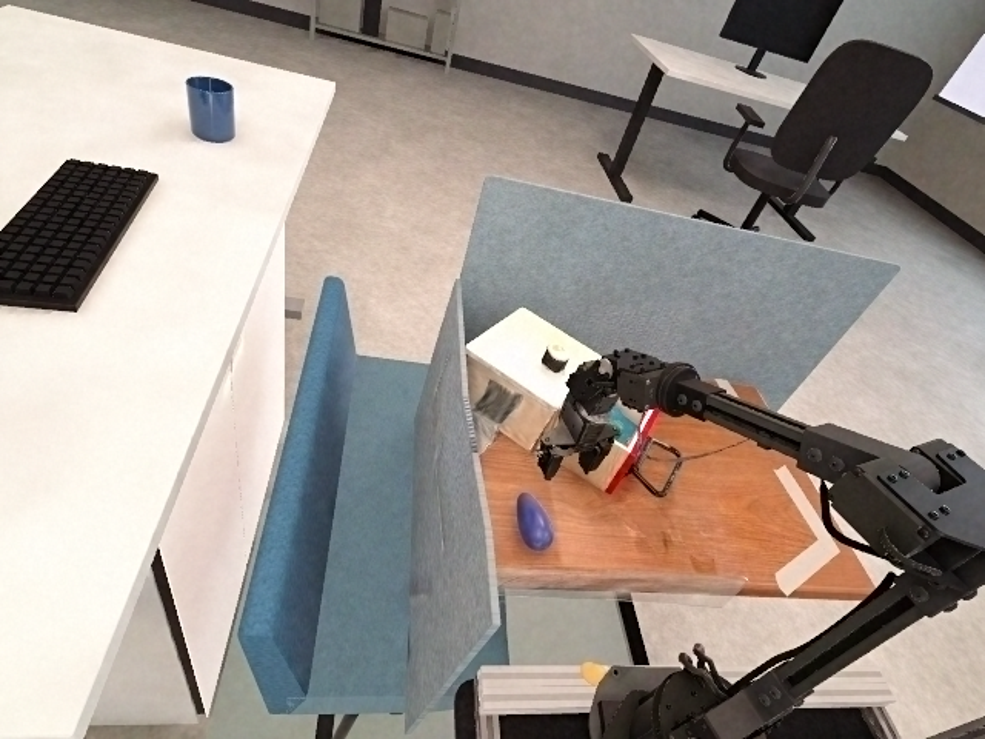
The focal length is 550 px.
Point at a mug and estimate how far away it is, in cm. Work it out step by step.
Pixel: (214, 94)
Edges: (208, 77), (213, 143)
Span in the image = √((213 − 208)² + (143 − 77)²) = 66 px
Real span ≈ 12.4 cm
Distance from the camera = focal length × real span / span in the image = 550 × 12.4 / 66 = 103.3 cm
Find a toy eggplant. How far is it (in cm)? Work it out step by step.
Pixel: (534, 528)
Edges: (524, 492), (543, 550)
Span in the image = √((543 − 524)² + (550 − 492)²) = 61 px
Real span ≈ 7.4 cm
Distance from the camera = focal length × real span / span in the image = 550 × 7.4 / 61 = 66.7 cm
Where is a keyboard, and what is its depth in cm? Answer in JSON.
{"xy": [73, 200], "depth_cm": 79.8}
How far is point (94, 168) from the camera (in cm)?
87.0
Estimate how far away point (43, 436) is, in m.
0.549
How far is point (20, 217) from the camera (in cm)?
74.5
